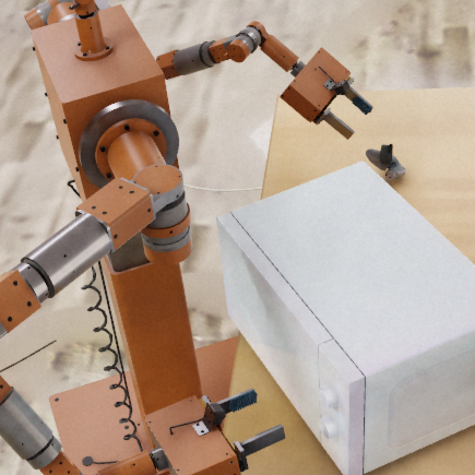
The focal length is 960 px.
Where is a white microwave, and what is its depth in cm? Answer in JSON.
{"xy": [368, 310], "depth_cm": 151.2}
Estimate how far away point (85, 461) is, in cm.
237.6
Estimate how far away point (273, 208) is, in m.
1.721
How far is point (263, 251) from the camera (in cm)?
164.5
